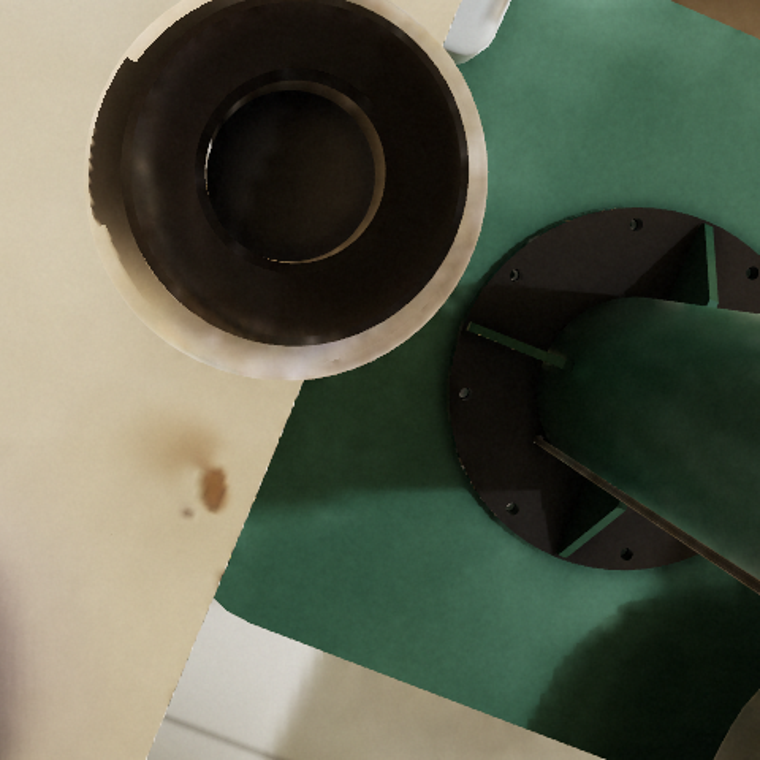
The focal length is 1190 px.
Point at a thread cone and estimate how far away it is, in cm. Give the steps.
Pixel: (281, 228)
Edges: (84, 190), (487, 190)
Span in pixels = 487 - 84 = 403 px
True span ≈ 4.3 cm
Depth = focal length · true span / span in pixels = 1190 · 4.3 / 403 = 12.7 cm
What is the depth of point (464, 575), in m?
0.837
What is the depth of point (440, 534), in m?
0.833
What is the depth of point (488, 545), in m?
0.835
